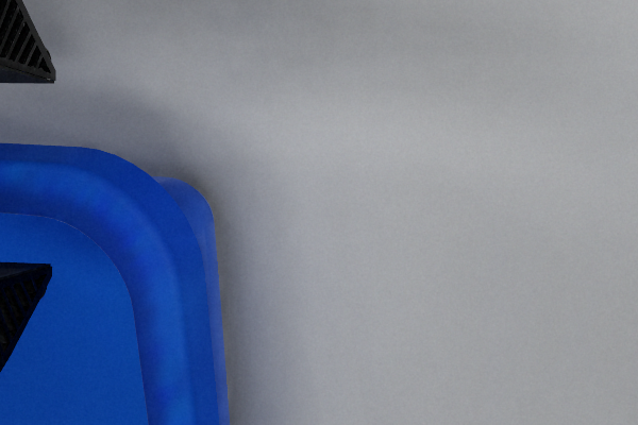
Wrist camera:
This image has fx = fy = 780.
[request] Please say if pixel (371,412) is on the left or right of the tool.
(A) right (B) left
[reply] (A) right
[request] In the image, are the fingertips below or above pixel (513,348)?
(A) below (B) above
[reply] (B) above
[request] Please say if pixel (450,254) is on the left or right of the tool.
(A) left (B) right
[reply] (B) right
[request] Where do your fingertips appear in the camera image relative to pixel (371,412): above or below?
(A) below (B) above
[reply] (B) above
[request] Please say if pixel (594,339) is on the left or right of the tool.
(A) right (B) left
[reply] (A) right
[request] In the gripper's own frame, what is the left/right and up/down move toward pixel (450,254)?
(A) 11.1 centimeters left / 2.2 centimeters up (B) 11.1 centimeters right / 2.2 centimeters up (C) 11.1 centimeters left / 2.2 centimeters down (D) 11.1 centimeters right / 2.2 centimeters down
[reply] (D) 11.1 centimeters right / 2.2 centimeters down
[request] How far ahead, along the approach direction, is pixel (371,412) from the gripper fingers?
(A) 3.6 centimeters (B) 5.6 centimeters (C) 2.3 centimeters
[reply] (B) 5.6 centimeters
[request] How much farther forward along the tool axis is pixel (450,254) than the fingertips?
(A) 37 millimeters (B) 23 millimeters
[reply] (A) 37 millimeters
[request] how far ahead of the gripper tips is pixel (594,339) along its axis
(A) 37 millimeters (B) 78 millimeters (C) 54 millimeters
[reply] (A) 37 millimeters
